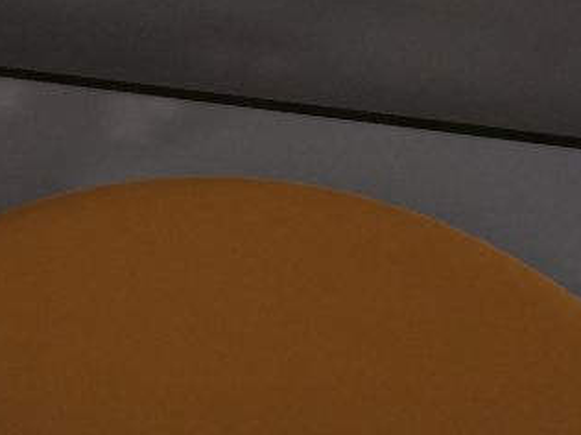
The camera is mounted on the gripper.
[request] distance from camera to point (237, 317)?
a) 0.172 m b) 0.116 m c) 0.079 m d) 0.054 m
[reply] c
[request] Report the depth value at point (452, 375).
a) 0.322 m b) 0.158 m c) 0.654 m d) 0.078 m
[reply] d
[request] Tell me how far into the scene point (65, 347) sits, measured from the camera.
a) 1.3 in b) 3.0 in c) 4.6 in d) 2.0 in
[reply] b
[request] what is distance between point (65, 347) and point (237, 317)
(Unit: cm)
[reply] 1.1 cm.
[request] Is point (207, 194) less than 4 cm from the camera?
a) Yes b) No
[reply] b
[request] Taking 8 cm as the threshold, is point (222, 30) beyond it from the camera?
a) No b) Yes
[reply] b
